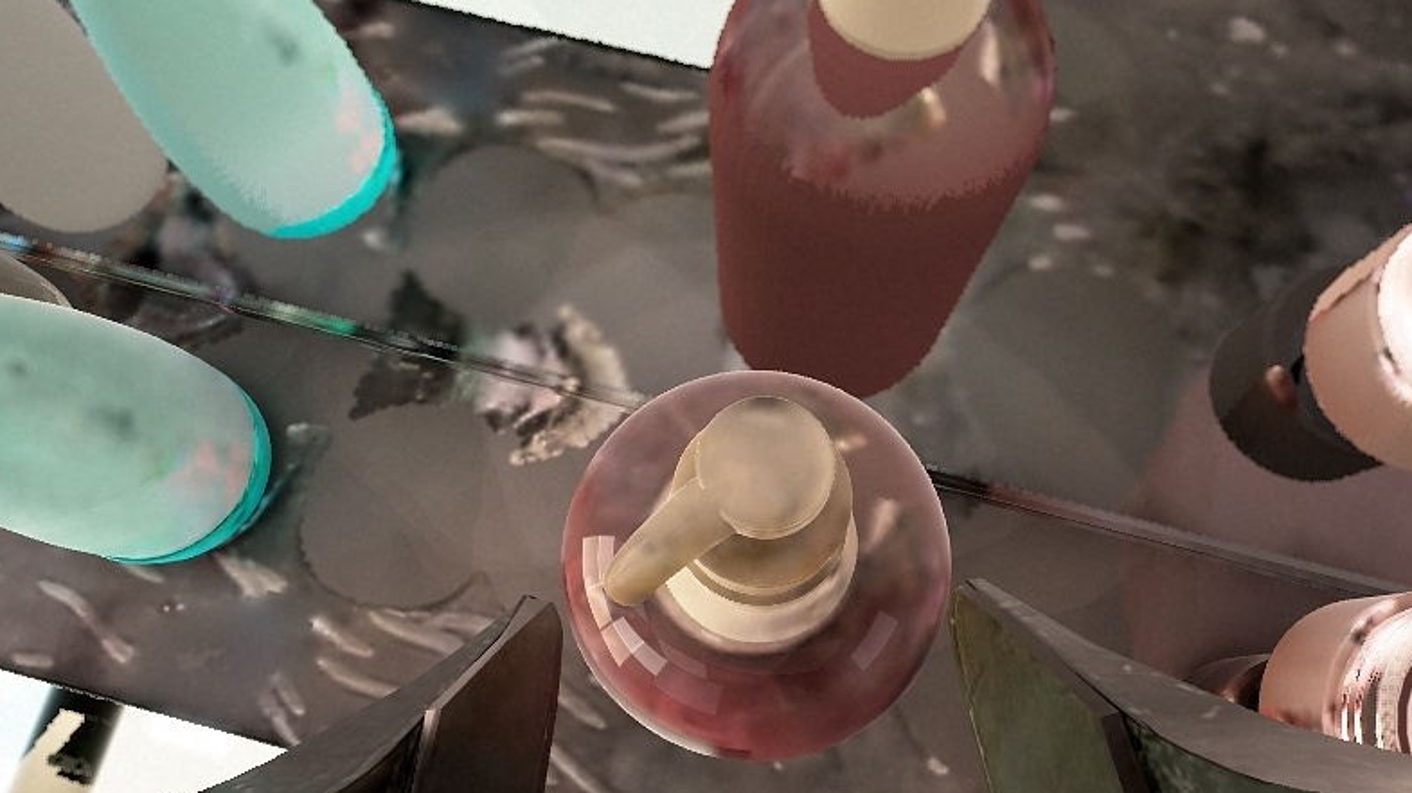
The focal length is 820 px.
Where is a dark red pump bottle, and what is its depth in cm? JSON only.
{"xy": [812, 621], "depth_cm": 16.9}
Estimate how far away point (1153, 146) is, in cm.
13.8
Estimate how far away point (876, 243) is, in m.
0.19
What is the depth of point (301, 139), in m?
0.21
